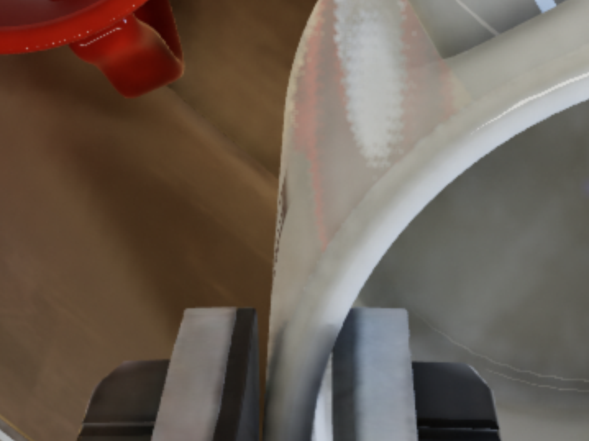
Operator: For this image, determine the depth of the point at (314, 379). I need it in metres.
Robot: Roughly 0.16 m
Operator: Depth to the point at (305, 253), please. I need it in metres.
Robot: Roughly 0.17 m
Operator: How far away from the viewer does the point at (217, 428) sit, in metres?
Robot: Roughly 0.15 m
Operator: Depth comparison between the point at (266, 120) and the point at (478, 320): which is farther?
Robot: The point at (266, 120)
